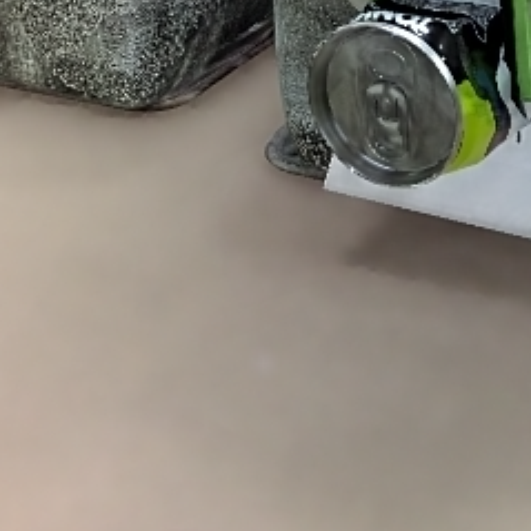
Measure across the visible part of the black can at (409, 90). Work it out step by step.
Physical size ~ 6.1 cm
Edge pixels: (322, 139), (501, 39)
Size in the image = sqrt((501 - 322)**2 + (139 - 39)**2) = 205 px
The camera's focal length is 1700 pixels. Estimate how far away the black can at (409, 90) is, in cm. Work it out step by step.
Depth = focal length * physical size / size in the image = 1700 * 6.1 / 205 = 50.6 cm
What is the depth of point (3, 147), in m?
0.791
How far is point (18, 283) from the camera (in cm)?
68.9
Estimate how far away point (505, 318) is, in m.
0.662
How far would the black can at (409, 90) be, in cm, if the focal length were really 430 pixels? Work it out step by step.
Depth = focal length * physical size / size in the image = 430 * 6.1 / 205 = 12.8 cm
